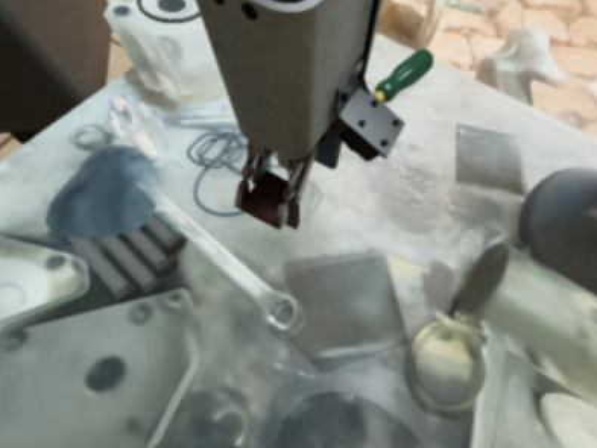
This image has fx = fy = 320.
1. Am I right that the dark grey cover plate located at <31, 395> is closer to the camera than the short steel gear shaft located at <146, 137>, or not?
Yep
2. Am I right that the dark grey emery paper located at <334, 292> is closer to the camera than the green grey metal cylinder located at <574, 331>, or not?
Nope
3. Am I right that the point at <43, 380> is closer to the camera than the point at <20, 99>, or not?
Yep
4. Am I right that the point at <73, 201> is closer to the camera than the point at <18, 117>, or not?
Yep
